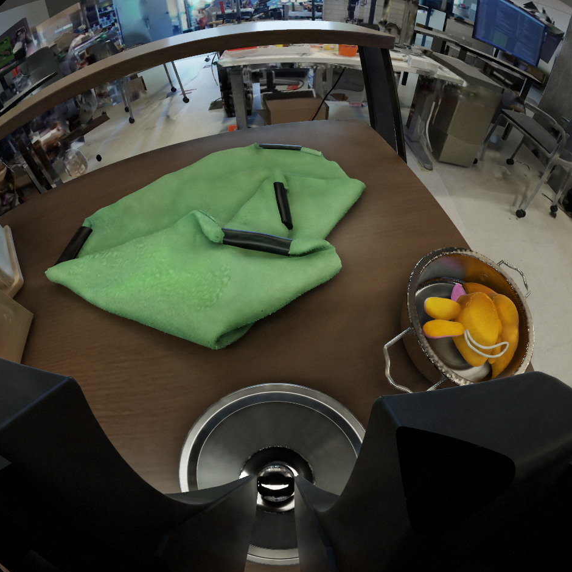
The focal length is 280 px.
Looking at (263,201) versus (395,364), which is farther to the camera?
(263,201)

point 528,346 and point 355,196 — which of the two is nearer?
point 528,346

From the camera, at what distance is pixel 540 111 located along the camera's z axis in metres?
0.810

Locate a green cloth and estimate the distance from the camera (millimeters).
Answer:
[232, 225], 196 millimeters

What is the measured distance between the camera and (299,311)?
178mm

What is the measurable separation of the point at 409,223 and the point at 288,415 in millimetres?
182

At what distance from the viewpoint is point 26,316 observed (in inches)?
6.45

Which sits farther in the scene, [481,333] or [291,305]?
[291,305]

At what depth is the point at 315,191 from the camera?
0.228 m

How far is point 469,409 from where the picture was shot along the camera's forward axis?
15 millimetres

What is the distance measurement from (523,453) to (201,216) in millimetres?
202

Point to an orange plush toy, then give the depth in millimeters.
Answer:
[479,342], 131 millimeters

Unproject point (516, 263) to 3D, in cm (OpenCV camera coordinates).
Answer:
(116.6, -11.7, 106.5)

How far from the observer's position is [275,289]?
6.13 inches

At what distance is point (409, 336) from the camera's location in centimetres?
15.2

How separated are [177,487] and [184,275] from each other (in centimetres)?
13.1

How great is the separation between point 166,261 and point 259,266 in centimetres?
7.4

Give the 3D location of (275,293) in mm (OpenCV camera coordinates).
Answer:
(-6, 4, 155)

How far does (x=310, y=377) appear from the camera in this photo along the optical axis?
0.509 ft
